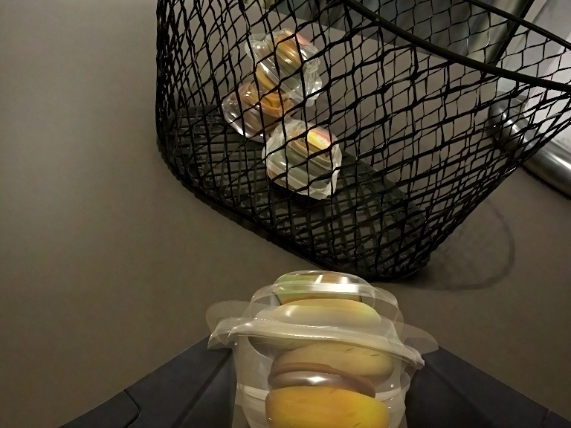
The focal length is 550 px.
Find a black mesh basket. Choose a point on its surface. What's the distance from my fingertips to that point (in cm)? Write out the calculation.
Where the fingertips would meet: at (316, 358), depth ~ 11.0 cm
Black mesh basket: at (192, 176), depth ~ 25.1 cm
Ahead = object depth - fingertip depth = 25.1 - 11.0 = 14.1 cm
Right of the fingertips ~ -4.8 cm
Down from the fingertips ~ -4.6 cm
Distance = sqrt(ahead**2 + right**2 + down**2) = sqrt(14.1**2 + (-4.8)**2 + (-4.6)**2) = 15.6 cm
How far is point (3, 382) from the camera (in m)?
0.145
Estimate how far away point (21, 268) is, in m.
0.178
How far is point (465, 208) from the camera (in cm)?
22.5
